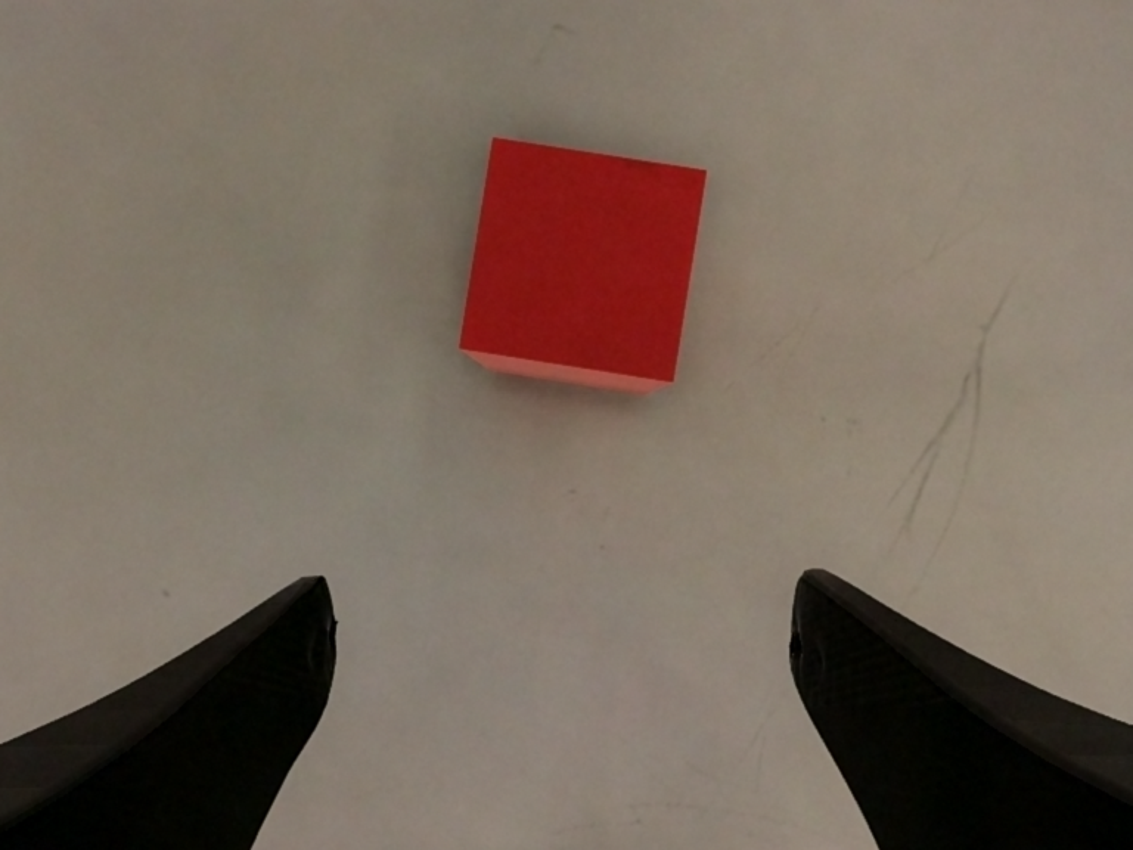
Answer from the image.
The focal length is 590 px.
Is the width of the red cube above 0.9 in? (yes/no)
yes
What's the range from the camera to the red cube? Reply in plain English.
The distance between the lens and the red cube is 5.3 in.
